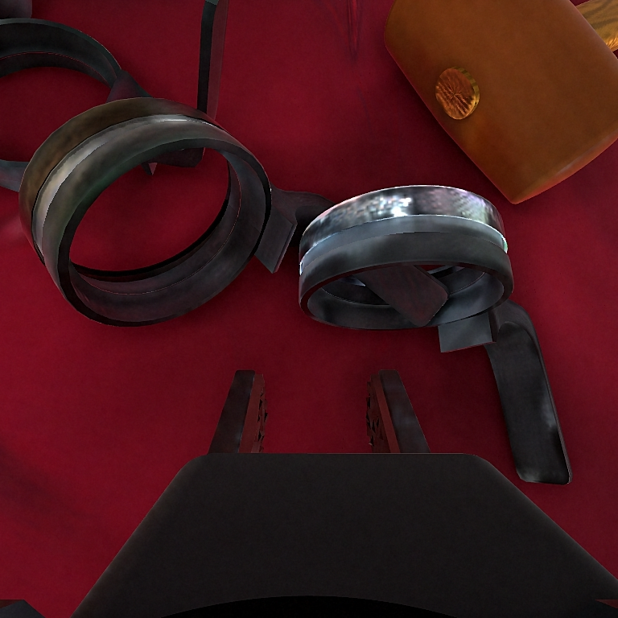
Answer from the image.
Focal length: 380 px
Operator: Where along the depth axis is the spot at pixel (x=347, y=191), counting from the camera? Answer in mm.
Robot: I'd say 186 mm.
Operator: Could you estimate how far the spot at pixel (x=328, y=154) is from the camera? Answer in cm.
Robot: The depth is 19.0 cm.
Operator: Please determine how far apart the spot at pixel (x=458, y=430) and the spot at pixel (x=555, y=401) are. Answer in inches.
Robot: approx 2.0 in
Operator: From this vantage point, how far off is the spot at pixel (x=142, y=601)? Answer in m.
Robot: About 0.014 m from the camera.
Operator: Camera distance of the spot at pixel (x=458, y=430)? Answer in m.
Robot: About 0.164 m from the camera.
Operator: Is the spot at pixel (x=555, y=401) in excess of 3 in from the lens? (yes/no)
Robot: Yes
